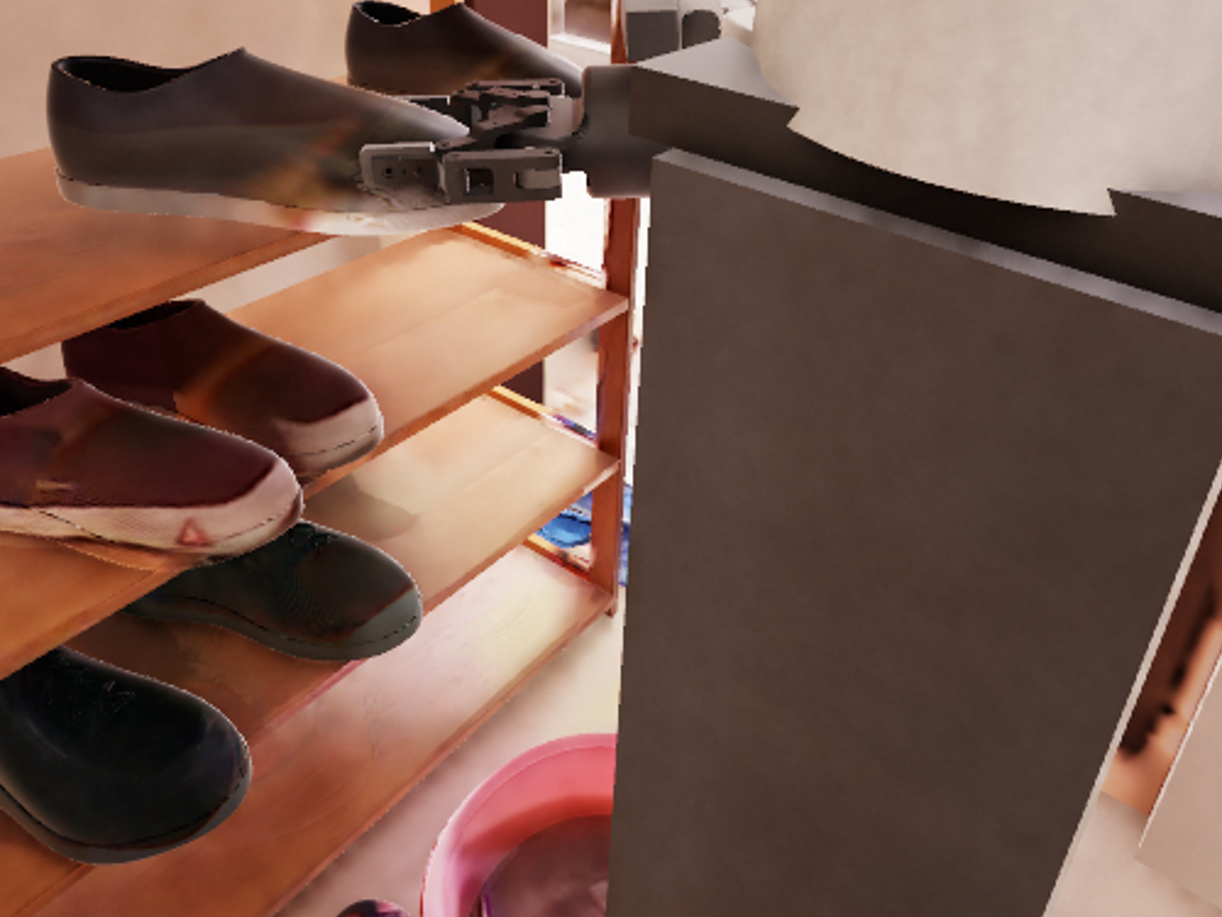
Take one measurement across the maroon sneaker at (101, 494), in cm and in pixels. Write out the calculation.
Physical size: about 9.3 cm
Edges: (85, 552), (126, 404)
Apparent size = sqrt((126 - 85)^2 + (552 - 404)^2) = 154 px
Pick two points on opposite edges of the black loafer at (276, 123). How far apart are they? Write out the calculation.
Physical size: about 8.6 cm
Edges: (266, 224), (282, 66)
Apparent size = sqrt((282 - 266)^2 + (224 - 66)^2) = 159 px
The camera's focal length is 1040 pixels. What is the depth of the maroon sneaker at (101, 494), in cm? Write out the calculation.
Depth = focal length * physical size / apparent size = 1040 * 9.3 / 154 = 62.8 cm
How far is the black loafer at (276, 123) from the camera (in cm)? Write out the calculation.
Depth = focal length * physical size / apparent size = 1040 * 8.6 / 159 = 56.3 cm
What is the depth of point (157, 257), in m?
0.597
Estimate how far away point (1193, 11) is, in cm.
19.8
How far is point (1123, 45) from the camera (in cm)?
20.0
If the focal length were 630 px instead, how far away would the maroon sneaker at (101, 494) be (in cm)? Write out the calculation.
Depth = focal length * physical size / apparent size = 630 * 9.3 / 154 = 38.0 cm
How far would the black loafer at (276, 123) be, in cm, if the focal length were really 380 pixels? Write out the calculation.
Depth = focal length * physical size / apparent size = 380 * 8.6 / 159 = 20.6 cm
